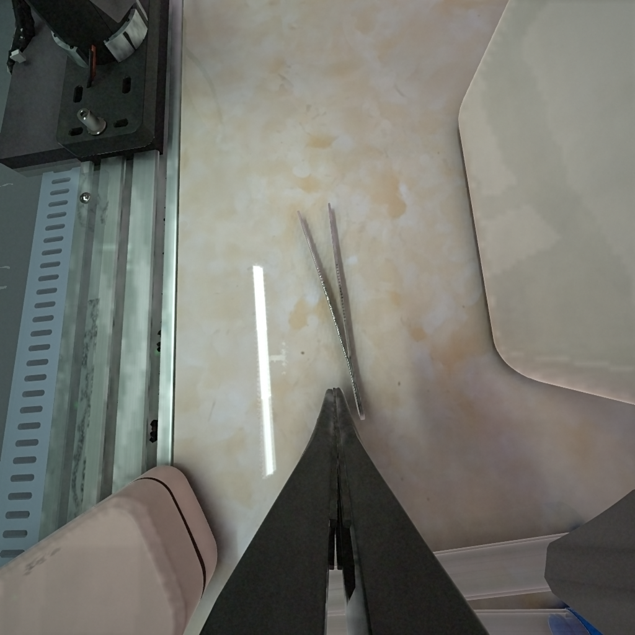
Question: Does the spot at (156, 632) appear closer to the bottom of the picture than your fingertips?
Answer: yes

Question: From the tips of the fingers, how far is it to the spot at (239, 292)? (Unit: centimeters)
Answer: 9 cm

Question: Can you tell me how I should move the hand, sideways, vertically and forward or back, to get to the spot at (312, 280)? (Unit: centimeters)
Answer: left: 2 cm, up: 4 cm, forward: 6 cm

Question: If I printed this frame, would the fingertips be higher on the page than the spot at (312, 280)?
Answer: no

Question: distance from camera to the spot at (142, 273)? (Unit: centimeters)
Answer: 14 cm

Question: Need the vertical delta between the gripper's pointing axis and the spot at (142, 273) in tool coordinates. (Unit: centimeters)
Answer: up: 5 cm

